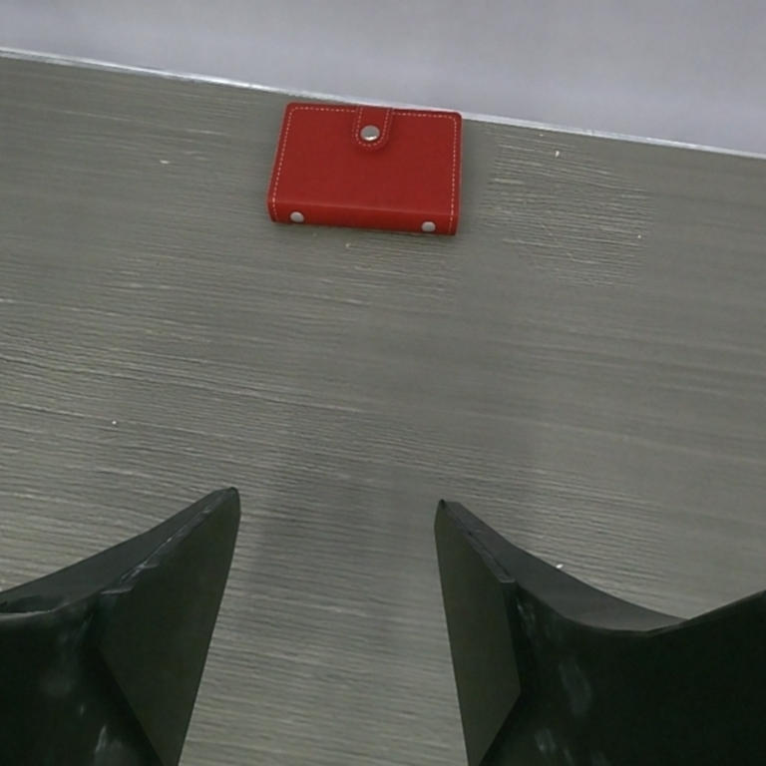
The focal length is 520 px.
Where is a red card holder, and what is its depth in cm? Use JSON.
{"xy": [334, 163], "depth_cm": 29.5}
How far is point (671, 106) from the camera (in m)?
0.344
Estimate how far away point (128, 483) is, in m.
0.245
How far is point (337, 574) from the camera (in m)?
0.230
